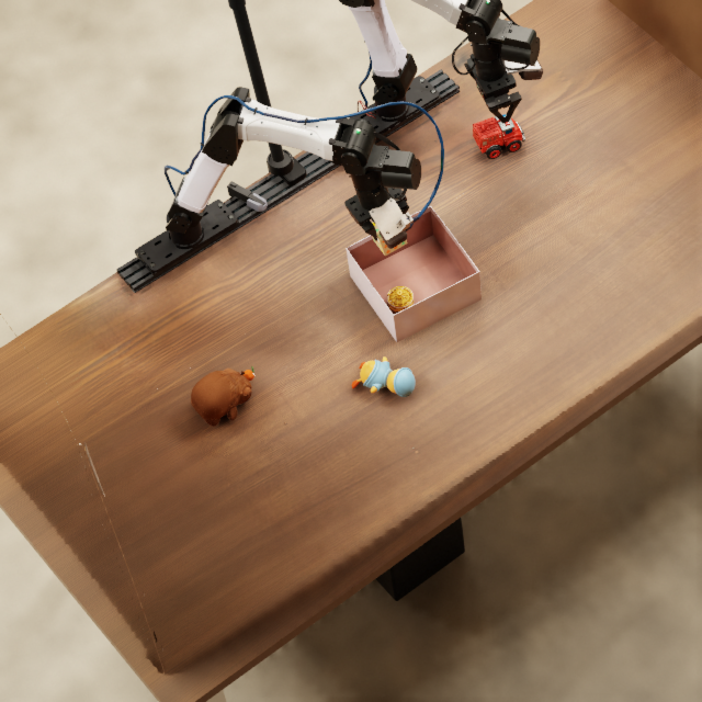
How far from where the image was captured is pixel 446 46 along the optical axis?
19.455ft

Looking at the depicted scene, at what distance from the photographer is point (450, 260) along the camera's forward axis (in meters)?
4.631

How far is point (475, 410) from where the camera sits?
4.433 m

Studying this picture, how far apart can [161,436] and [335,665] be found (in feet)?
2.593

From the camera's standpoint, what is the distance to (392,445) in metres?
4.407

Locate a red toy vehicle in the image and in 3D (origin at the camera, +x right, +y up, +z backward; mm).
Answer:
(494, 131), at (283, 435, -4720)

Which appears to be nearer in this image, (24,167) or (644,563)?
(644,563)

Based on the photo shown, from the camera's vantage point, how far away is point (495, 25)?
450.2cm

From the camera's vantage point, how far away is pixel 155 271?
465.0cm

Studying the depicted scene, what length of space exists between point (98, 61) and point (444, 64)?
137.5 cm

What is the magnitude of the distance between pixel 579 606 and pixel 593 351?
75.4cm

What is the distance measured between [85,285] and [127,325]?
101.9cm

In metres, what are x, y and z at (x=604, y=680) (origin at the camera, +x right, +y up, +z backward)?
(0.522, -0.678, -4.913)

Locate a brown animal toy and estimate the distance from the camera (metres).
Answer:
[208,397], 4.412 metres

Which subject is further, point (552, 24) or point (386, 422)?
point (552, 24)

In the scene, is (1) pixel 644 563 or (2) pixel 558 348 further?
(1) pixel 644 563

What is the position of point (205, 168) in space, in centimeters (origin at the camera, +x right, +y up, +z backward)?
(-27.0, 33.9, -443.9)

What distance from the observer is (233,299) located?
15.187 ft

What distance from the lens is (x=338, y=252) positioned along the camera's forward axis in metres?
4.670
